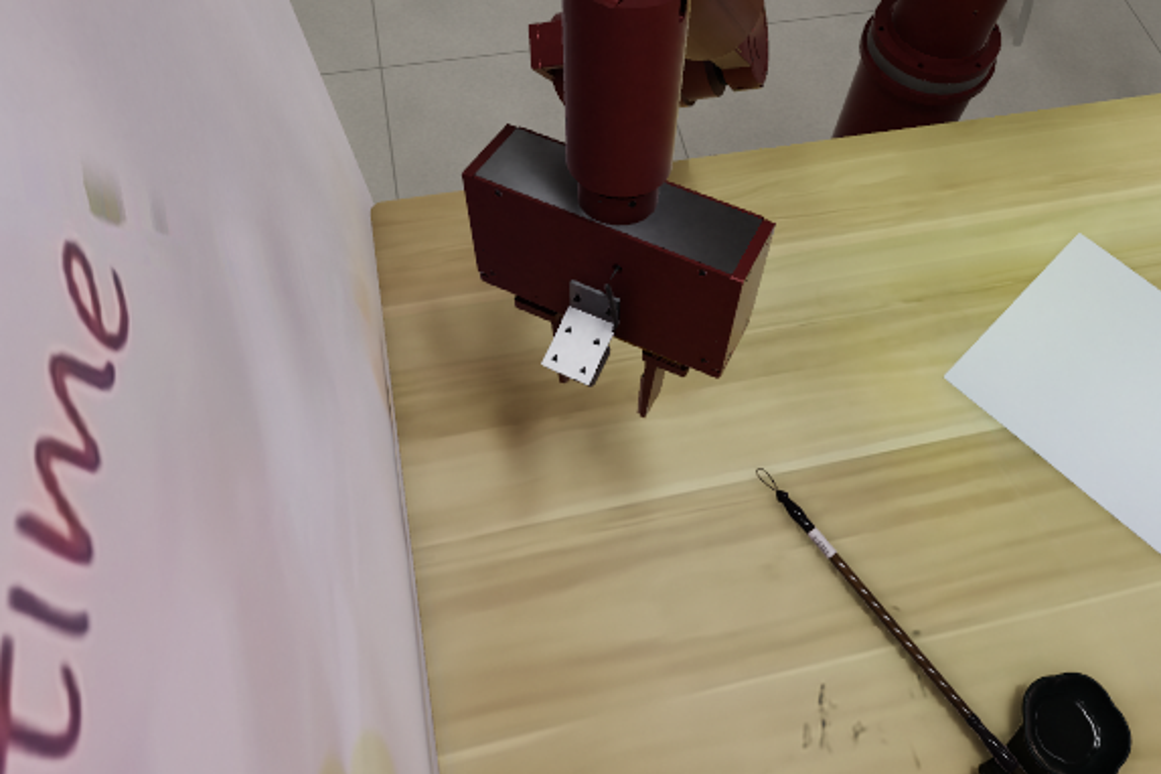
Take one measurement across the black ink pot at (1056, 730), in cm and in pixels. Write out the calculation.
Real size ≈ 7.1 cm
Opposite edges: (1021, 712), (1130, 751)
Apparent size = sqrt((1130 - 1021)^2 + (751 - 712)^2) = 116 px
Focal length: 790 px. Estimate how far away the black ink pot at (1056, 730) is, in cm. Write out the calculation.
Distance = focal length * real size / apparent size = 790 * 7.1 / 116 = 48.4 cm
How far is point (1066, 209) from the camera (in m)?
0.717
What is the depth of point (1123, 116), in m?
0.771
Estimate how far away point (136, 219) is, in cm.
26.5
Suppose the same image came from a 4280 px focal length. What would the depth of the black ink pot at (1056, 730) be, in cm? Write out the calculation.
Distance = focal length * real size / apparent size = 4280 * 7.1 / 116 = 262.0 cm
